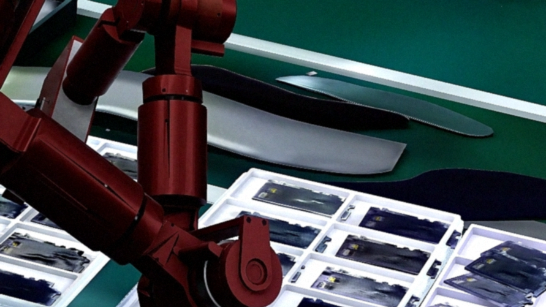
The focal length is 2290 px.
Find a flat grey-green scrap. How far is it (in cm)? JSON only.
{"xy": [331, 89], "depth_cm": 296.8}
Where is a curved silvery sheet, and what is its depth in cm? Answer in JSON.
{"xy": [304, 141], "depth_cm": 280.4}
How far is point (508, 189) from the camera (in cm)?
275.6
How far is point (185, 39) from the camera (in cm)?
219.0
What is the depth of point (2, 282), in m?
2.404
